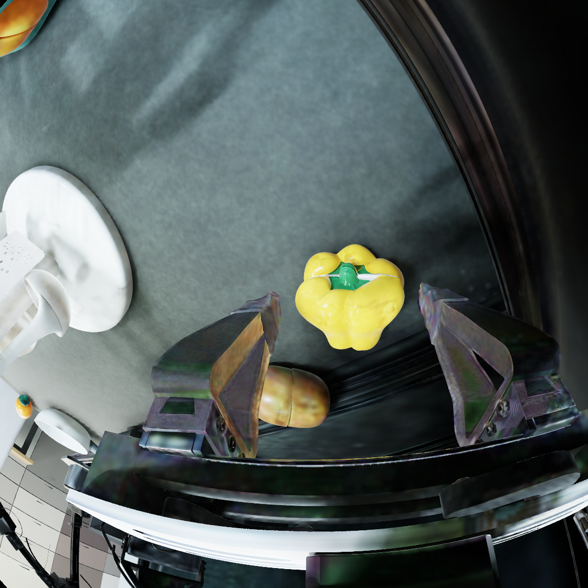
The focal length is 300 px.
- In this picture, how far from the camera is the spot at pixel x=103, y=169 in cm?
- 12.8 cm
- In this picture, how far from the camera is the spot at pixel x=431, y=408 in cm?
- 26.9 cm
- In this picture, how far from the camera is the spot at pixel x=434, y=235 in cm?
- 15.8 cm
